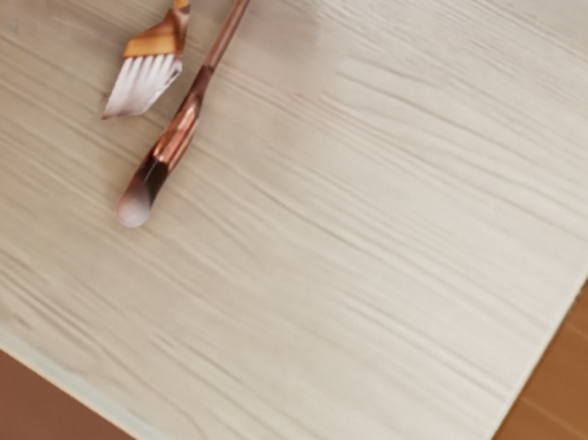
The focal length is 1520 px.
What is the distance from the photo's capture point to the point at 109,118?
0.632 meters

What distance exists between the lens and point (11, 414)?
790 millimetres

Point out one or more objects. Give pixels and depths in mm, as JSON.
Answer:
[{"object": "flat paintbrush", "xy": [167, 45], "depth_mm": 648}, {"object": "slim makeup brush", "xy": [147, 187], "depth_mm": 611}]

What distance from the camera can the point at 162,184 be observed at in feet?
2.026

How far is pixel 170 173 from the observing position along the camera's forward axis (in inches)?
24.44

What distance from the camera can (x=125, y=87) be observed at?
2.095ft

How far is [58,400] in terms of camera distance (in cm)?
70.7
